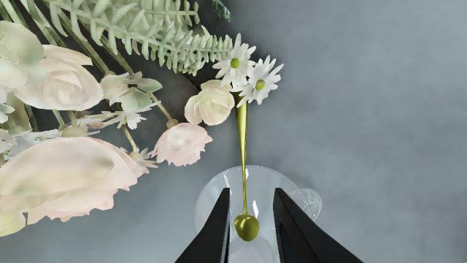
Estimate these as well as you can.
[request] From the wrist camera view, how far is the gold long-handled spoon from the fingertips? Round it.
[reply] 13 cm, roughly.
[request] From the tips of the fingers, how far forward along the approach axis is the spot at (141,248)? Round it.
[reply] I'd say 7 cm.
[request] how far to the spot at (121,218) from gripper tips in each direction
Round it.
[reply] 13 cm left, 10 cm down and 7 cm forward, gripper frame.
[request] lateral/vertical alignment correction for the spot at (141,248)
Round it.
[reply] The offset is 12 cm left and 16 cm down.
[request] In order to align with the spot at (62,105), should the arm translate left or right?
[reply] The spot at (62,105)? left.
